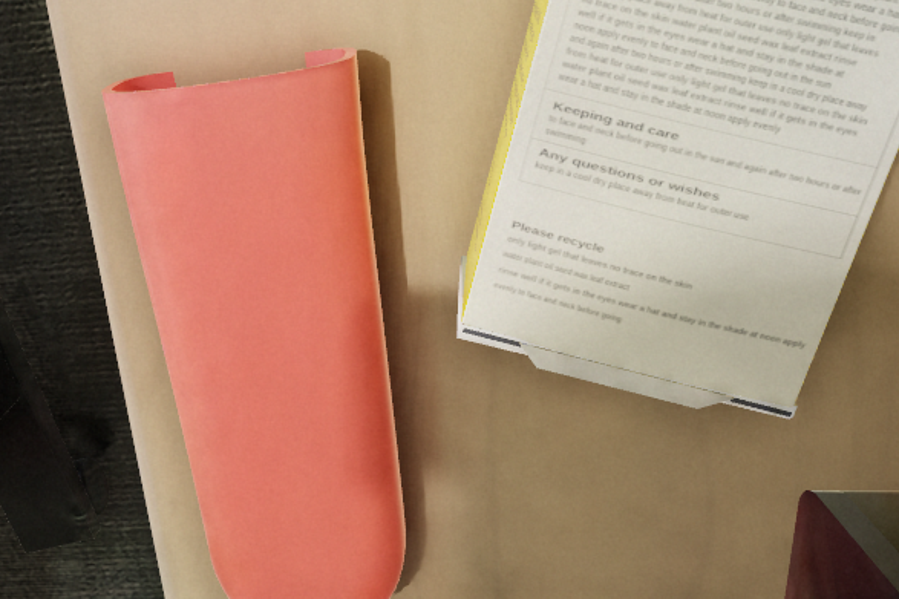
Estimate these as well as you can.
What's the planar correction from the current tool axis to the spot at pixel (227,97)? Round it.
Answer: Left: 2 centimetres, up: 3 centimetres
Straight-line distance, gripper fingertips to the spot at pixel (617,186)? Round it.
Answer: 8 centimetres
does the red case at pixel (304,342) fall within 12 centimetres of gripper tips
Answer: Yes
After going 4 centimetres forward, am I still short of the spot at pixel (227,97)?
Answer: Yes
